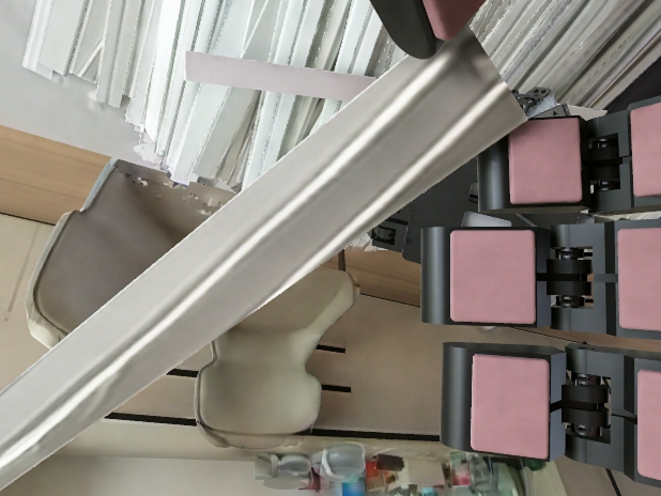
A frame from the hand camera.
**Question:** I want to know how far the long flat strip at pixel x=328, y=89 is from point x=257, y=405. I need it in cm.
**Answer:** 143.8

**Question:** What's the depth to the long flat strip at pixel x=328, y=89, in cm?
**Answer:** 52.4

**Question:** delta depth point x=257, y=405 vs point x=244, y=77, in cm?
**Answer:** 122.0

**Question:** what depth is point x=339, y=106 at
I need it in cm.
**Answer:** 56.2

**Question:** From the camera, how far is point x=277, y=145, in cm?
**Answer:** 62.3

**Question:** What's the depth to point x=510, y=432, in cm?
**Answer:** 11.6

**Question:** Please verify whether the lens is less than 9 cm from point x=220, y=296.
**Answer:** no

